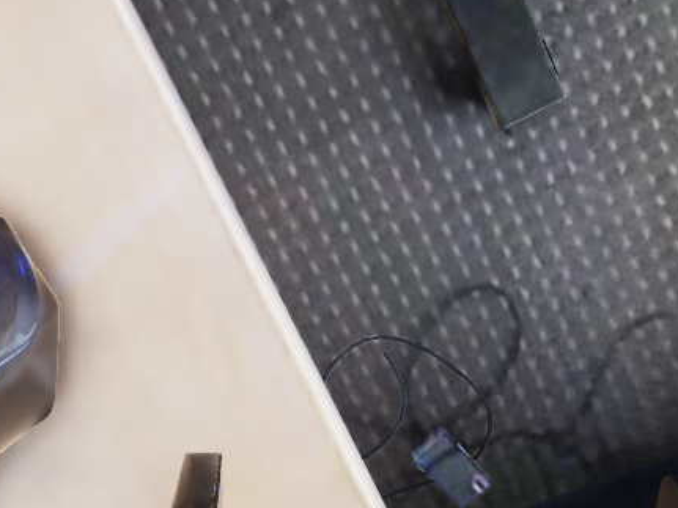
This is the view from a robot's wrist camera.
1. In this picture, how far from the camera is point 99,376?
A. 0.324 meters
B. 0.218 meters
B. 0.218 meters
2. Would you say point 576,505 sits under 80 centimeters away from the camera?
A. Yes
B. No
B. No
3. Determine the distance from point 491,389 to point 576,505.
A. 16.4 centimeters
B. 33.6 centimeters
A. 16.4 centimeters
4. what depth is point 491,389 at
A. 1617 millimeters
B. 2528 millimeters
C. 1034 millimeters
C. 1034 millimeters
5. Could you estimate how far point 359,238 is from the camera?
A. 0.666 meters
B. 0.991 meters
B. 0.991 meters
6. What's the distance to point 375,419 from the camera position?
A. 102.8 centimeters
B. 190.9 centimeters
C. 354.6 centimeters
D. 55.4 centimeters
A. 102.8 centimeters
